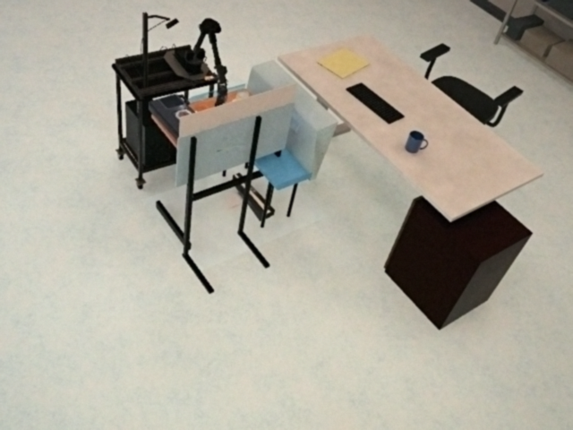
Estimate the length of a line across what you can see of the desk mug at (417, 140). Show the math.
True size ≈ 11.7 cm
Edges: (411, 153), (421, 133)
Size in pixels = √((421 − 411)² + (153 − 133)²) = 22 px
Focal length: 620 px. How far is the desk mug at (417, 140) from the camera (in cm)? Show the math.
Depth = focal length × true size / size in pixels = 620 × 11.7 / 22 = 329.7 cm
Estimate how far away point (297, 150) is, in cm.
342.3
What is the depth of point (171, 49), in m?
3.55
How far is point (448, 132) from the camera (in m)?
3.48
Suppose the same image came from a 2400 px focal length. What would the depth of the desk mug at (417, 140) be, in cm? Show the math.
Depth = focal length × true size / size in pixels = 2400 × 11.7 / 22 = 1276.4 cm
